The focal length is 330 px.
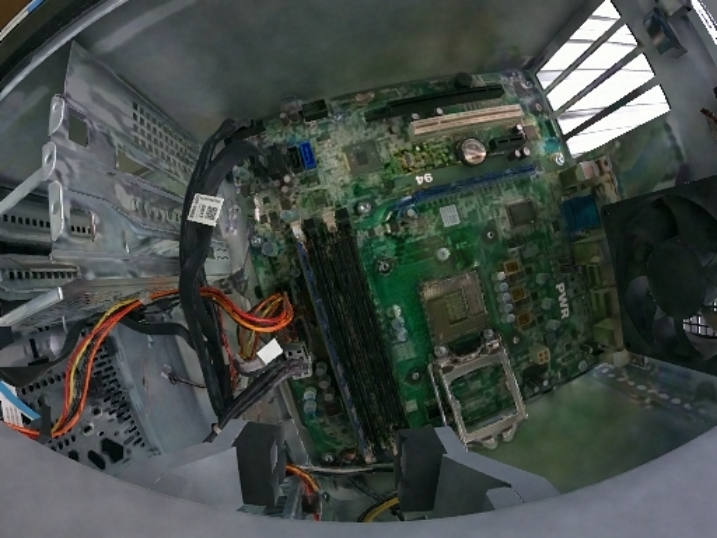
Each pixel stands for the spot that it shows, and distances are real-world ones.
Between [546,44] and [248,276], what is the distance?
27.8cm

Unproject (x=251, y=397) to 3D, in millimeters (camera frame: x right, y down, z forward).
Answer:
(-55, 66, 154)

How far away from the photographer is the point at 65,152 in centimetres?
7.3

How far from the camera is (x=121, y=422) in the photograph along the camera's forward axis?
0.194 metres

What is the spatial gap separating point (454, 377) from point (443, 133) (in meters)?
0.161

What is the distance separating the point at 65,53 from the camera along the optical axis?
7.7 centimetres

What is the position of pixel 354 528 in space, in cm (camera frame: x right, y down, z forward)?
(0.0, 3.2, 3.2)

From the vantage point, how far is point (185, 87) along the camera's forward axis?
0.142 metres

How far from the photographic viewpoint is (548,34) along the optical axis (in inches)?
6.40

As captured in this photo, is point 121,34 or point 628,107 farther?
point 628,107

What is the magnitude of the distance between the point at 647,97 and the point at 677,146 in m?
0.230

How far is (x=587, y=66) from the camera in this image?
22.8 centimetres

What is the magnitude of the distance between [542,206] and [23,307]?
11.60 inches

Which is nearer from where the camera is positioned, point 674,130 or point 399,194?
point 674,130

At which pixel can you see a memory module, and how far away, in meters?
[311, 290], 0.176 meters

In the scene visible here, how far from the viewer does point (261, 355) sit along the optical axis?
145 mm

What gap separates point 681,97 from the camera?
0.093 metres

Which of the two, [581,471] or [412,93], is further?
[412,93]
